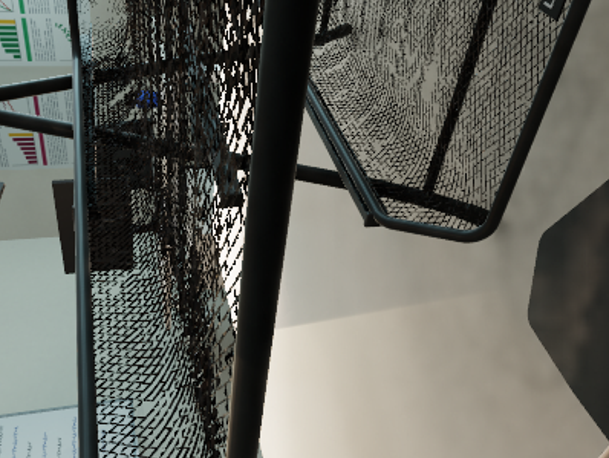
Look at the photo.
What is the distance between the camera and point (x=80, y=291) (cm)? 23.8
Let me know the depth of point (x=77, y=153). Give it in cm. 30.9
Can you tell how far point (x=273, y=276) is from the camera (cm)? 8.9
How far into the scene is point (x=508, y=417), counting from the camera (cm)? 35.2
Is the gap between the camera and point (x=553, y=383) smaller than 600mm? yes
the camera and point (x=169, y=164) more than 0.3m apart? no
